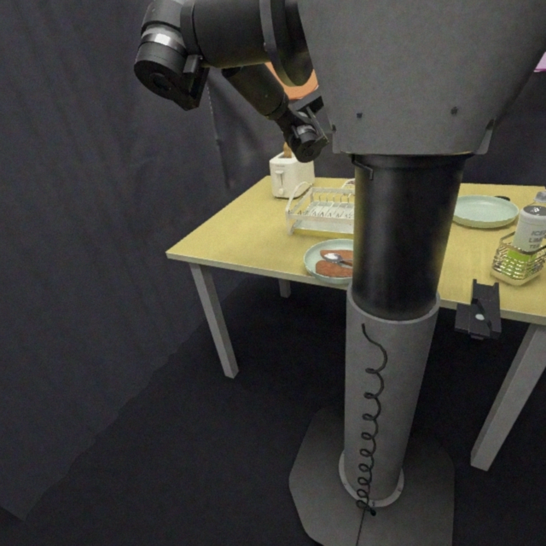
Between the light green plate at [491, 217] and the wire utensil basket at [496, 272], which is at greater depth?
The light green plate.
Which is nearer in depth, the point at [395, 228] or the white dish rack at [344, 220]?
The point at [395, 228].
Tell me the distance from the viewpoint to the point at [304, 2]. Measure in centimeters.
Around 37.3 centimeters.
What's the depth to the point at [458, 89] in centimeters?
Around 34.2 centimeters.
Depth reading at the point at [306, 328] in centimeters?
Around 175.4 centimeters.
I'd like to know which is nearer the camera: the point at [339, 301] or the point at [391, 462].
The point at [391, 462].
